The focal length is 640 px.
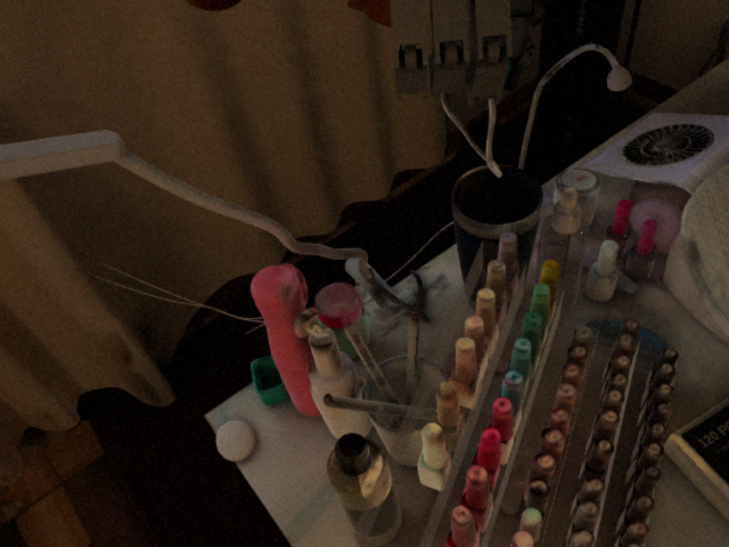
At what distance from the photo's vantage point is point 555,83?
128.4 cm

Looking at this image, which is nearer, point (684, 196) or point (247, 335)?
point (684, 196)

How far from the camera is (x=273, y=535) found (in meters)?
1.38

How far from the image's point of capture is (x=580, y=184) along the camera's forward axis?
76.8 centimetres

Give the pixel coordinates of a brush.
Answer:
[340, 405]

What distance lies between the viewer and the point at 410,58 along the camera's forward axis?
49.2cm

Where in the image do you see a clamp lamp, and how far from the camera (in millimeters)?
(57, 156), 447 millimeters

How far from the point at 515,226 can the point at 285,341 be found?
244 millimetres

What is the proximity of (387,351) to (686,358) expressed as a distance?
326mm

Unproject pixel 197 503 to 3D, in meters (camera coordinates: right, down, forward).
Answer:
(-0.376, 0.518, 1.454)

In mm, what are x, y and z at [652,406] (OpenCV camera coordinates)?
(273, 126, 594)

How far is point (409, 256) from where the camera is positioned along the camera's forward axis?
183.8 cm

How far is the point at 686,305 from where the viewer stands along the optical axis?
713 millimetres

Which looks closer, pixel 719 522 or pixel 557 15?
pixel 719 522

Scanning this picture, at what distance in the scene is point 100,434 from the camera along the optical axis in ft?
5.27

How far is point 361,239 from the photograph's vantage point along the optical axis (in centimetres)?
190.8

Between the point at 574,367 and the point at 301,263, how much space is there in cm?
139.0

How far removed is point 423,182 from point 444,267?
1262mm

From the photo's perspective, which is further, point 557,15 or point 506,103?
point 506,103
